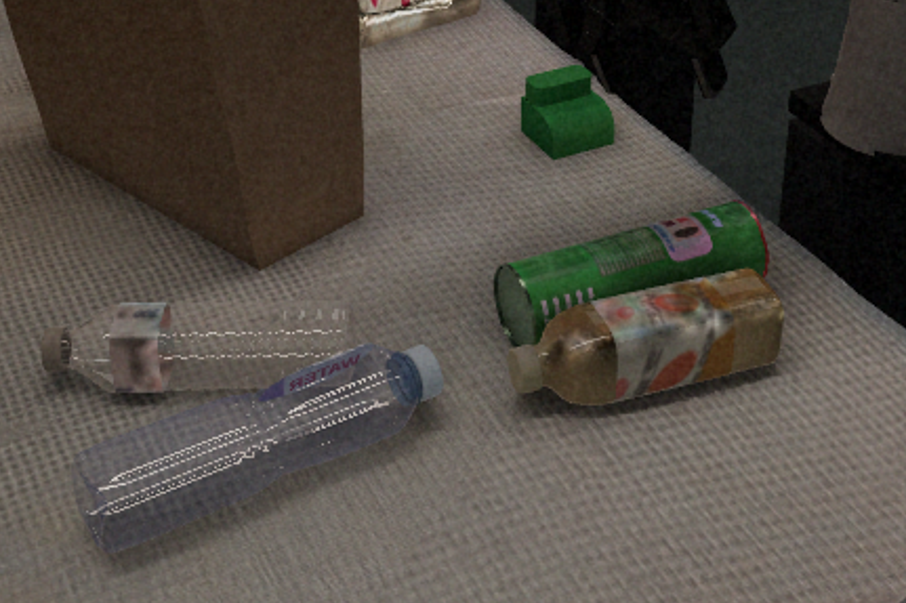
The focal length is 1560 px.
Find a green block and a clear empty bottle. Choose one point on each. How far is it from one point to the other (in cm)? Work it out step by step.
Green block: at (566, 91), depth ~ 136.9 cm
Clear empty bottle: at (293, 339), depth ~ 104.4 cm
Difference across the image ~ 24.5 cm
Depth difference = 136.9 - 104.4 = 32.5 cm
Total distance = sqrt(difference across the image**2 + depth difference**2) = sqrt(24.5**2 + 32.5**2) = 40.7 cm
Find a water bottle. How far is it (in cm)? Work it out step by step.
Pixel: (215, 473)
Edge pixels: (77, 510), (418, 374)
Apparent span = sqrt((418 - 77)**2 + (510 - 374)**2) = 367 px
Physical span ~ 22.0 cm
Depth = focal length * physical span / apparent span = 1560 * 22.0 / 367 = 93.5 cm
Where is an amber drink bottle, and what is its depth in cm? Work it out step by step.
Pixel: (631, 326)
Edge pixels: (540, 365), (783, 311)
Apparent span = sqrt((783 - 540)**2 + (365 - 311)**2) = 249 px
Physical span ~ 17.4 cm
Depth = focal length * physical span / apparent span = 1560 * 17.4 / 249 = 109.0 cm
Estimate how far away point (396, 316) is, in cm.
114.8
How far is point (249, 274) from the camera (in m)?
1.190
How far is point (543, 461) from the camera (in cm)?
101.3
